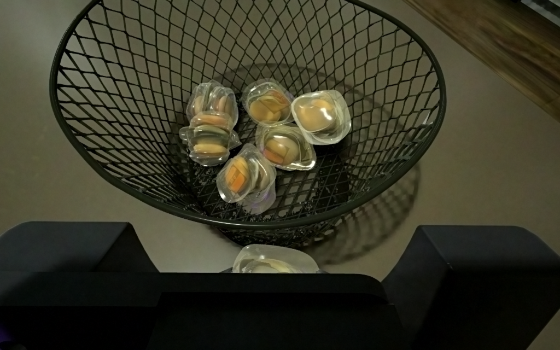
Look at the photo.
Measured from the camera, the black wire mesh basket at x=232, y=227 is 10.5 cm away.
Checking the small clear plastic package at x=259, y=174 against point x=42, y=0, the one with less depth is the small clear plastic package at x=259, y=174.
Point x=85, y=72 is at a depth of 16.4 cm.
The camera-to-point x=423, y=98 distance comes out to 28.0 cm.
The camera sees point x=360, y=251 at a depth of 21.0 cm.
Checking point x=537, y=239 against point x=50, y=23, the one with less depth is point x=537, y=239.
